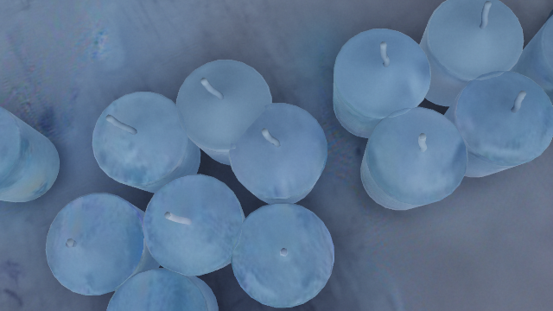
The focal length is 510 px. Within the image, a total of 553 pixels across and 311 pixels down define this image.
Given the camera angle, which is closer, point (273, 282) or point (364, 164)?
point (273, 282)

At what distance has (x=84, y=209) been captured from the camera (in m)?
0.19

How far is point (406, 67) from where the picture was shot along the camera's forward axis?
0.20m

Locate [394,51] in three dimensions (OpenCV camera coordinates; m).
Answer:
(0.046, -0.040, 0.199)

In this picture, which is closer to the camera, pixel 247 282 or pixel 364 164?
pixel 247 282

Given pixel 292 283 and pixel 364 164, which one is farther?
pixel 364 164

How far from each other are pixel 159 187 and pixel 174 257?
34mm

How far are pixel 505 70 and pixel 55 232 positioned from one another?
0.18 meters

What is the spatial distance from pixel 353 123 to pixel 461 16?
2.33 inches

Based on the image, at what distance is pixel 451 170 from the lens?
19.0 centimetres

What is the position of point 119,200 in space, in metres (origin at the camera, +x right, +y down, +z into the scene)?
(-0.059, 0.017, 0.194)

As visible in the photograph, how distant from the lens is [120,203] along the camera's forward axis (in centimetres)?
19.4

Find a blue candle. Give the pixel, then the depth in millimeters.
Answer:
[227,104], 194 millimeters

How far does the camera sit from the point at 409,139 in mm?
189

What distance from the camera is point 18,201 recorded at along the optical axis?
231mm

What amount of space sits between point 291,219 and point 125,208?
63 millimetres

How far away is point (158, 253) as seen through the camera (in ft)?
0.62

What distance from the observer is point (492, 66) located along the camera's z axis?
0.653ft
